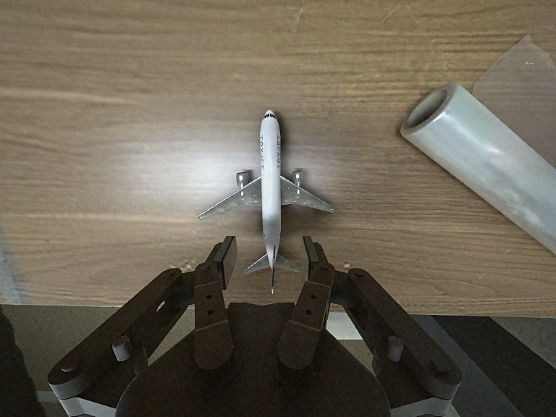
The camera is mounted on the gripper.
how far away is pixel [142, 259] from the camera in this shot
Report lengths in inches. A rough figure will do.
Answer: 8
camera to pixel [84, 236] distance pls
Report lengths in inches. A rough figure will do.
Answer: 8
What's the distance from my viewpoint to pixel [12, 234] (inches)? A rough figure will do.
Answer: 8
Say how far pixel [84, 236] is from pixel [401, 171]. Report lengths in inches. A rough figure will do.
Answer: 13
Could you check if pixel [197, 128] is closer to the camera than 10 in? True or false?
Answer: true
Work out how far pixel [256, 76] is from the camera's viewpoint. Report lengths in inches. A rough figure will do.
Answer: 7
